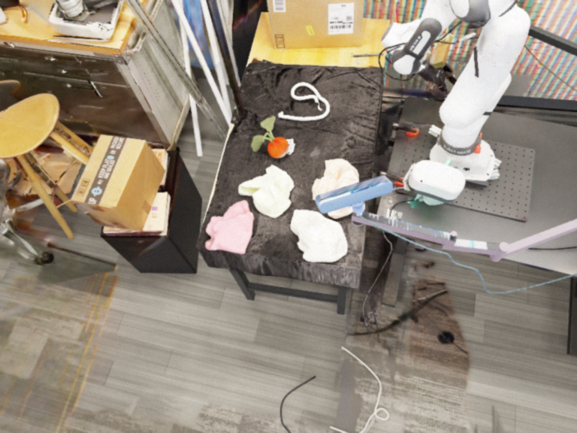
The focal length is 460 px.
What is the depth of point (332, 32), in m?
1.95
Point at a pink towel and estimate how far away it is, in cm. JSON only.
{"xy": [230, 235], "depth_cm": 162.5}
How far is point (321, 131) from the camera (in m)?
1.84
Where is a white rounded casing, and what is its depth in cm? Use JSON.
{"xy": [439, 186], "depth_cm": 142.8}
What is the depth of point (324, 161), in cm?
177.9
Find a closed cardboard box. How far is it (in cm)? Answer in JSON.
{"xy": [111, 185], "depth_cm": 189.5}
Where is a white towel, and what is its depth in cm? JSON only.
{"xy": [322, 246], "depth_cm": 156.4}
